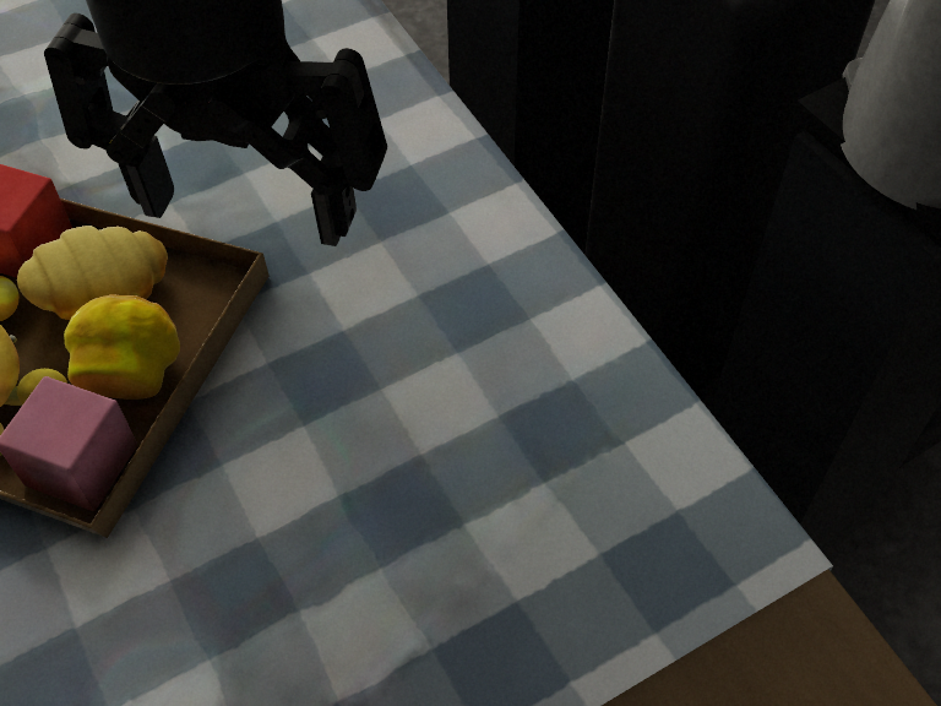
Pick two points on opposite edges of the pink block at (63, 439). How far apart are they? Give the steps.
Actual size: about 6.6 cm
Edge pixels: (19, 410), (118, 474)
Apparent size = sqrt((118 - 19)^2 + (474 - 410)^2) = 118 px
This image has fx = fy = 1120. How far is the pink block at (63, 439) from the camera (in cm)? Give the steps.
Distance = focal length * actual size / apparent size = 1120 * 6.6 / 118 = 62.6 cm
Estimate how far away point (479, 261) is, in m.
0.748
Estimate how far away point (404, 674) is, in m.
0.587
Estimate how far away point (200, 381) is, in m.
0.688
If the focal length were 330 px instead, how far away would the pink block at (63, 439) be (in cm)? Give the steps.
Distance = focal length * actual size / apparent size = 330 * 6.6 / 118 = 18.5 cm
